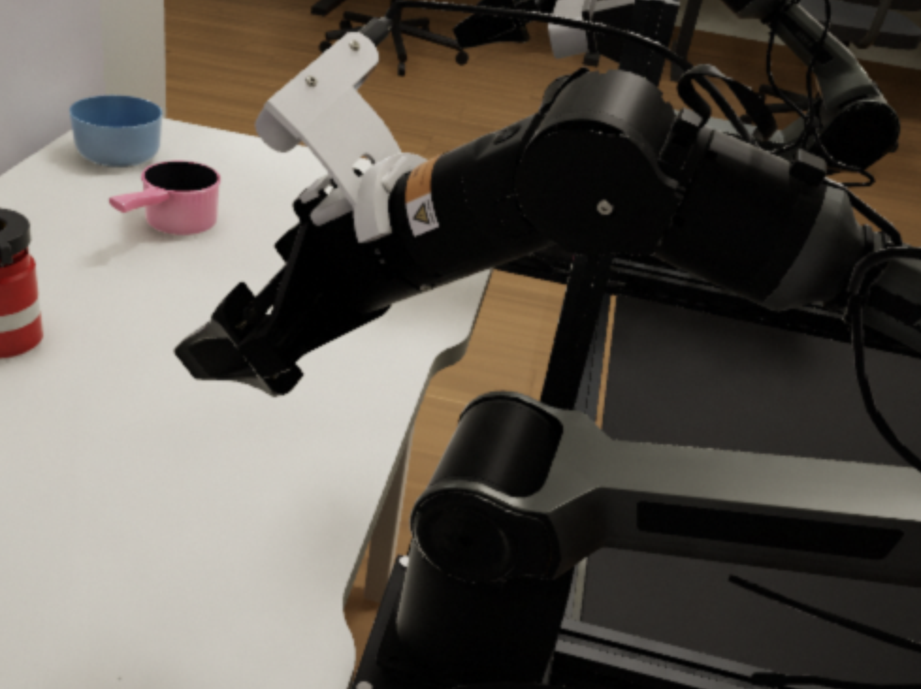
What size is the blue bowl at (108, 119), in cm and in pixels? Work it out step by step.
True span ~ 10.7 cm
Edges: (72, 130), (161, 130)
Span in pixels = 161 - 72 = 89 px
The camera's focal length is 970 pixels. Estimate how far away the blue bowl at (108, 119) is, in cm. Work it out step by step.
Distance from the camera = focal length * true span / span in pixels = 970 * 10.7 / 89 = 116.6 cm
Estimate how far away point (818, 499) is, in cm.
44.4
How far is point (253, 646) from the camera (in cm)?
63.7
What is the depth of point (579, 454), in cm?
49.5
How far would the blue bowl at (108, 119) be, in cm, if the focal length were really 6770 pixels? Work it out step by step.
Distance from the camera = focal length * true span / span in pixels = 6770 * 10.7 / 89 = 813.9 cm
